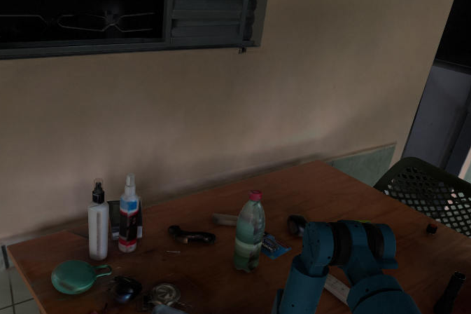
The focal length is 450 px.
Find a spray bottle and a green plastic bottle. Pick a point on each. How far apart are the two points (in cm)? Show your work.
Spray bottle: at (130, 198), depth: about 107.5 cm
Green plastic bottle: at (250, 242), depth: about 108.5 cm
Difference across the image: about 30.4 cm
Depth difference = 108.5 - 107.5 = 1.0 cm
Total distance = sqrt(difference across the image^2 + depth difference^2) = sqrt(30.4^2 + 1.0^2) = 30.4 cm
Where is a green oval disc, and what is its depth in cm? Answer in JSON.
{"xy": [71, 270], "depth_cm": 101.0}
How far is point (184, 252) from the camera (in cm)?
117.7
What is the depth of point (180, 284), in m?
1.068
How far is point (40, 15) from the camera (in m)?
1.189
